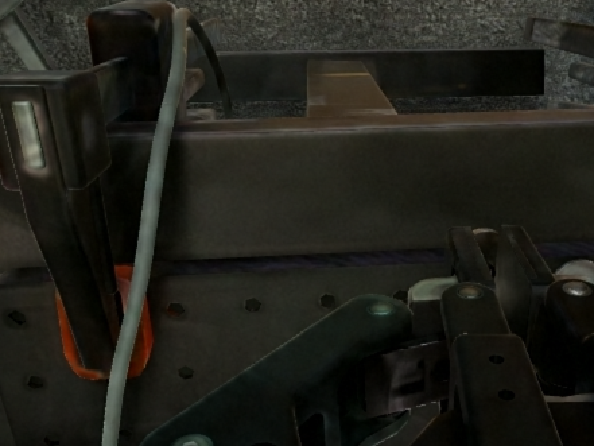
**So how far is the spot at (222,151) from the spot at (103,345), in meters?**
Approx. 0.071 meters.

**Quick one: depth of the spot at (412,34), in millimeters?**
Approx. 973 millimeters.

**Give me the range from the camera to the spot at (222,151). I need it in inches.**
Approx. 8.0 inches.

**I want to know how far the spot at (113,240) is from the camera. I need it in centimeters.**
Approx. 21.6 centimeters.

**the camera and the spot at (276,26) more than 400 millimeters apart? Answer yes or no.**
Yes.

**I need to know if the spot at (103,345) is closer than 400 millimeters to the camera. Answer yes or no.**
Yes.

